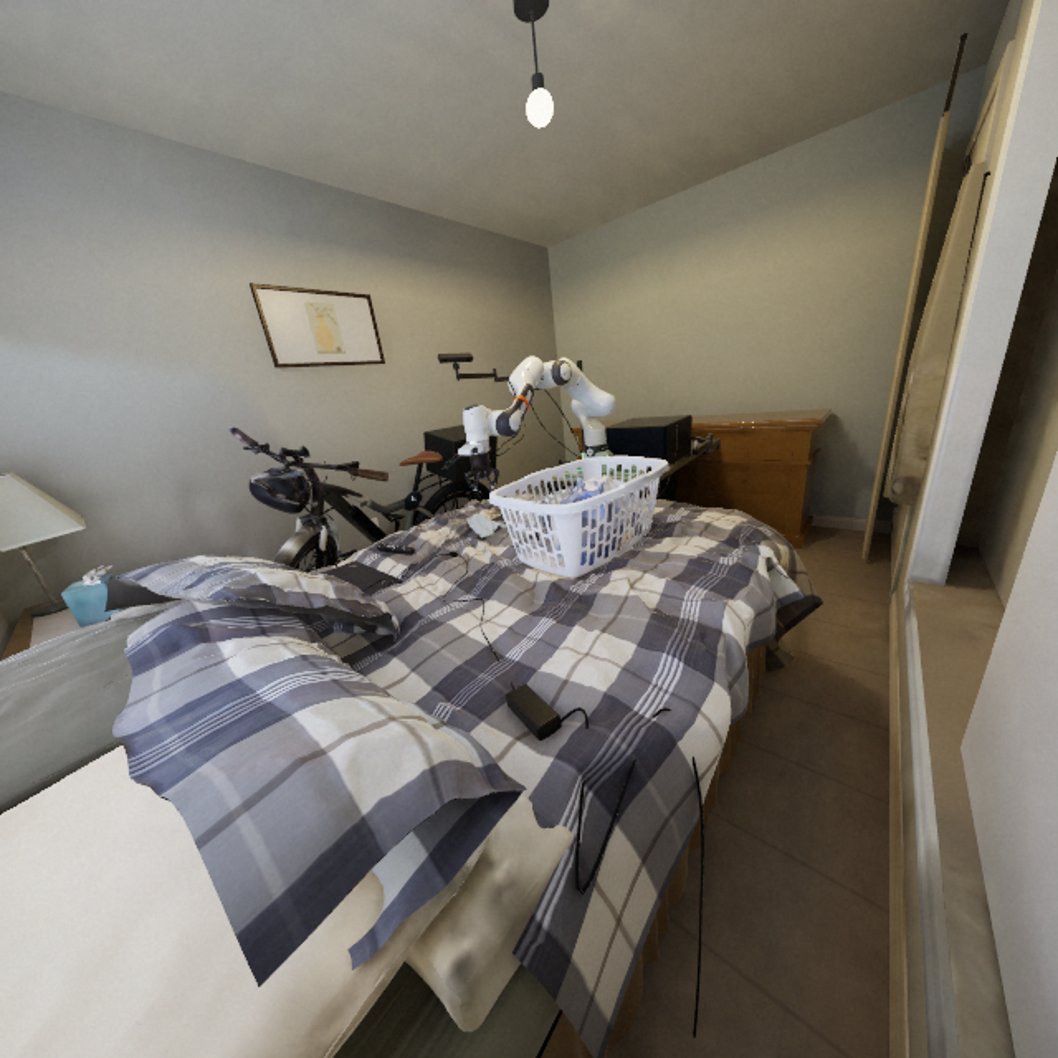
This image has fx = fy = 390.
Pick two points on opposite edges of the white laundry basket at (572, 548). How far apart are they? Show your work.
True size ≈ 53.7 cm
Opposite edges: (513, 543), (659, 478)
Size in pixels = √((659 - 513)² + (543 - 478)²) = 160 px
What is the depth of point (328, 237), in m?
2.242
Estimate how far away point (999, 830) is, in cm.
61.8
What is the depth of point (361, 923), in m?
0.387
